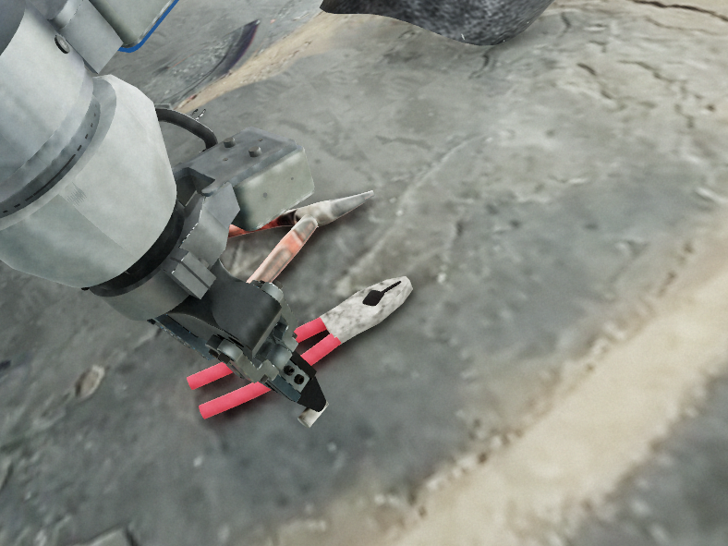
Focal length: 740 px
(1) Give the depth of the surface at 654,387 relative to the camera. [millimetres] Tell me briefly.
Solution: It's about 399 millimeters away.
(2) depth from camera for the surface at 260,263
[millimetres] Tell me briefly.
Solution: 608 millimeters from the camera.
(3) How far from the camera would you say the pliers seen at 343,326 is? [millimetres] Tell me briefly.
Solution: I'd estimate 502 millimeters.
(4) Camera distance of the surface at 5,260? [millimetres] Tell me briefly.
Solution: 274 millimeters or so.
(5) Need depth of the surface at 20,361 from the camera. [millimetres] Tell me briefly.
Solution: Estimated at 626 millimeters.
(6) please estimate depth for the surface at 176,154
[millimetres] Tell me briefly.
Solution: Roughly 799 millimeters from the viewpoint.
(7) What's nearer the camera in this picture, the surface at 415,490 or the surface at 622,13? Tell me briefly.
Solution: The surface at 415,490 is the nearer one.
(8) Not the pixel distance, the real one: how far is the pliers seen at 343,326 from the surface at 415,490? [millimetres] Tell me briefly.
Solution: My estimate is 136 millimeters.
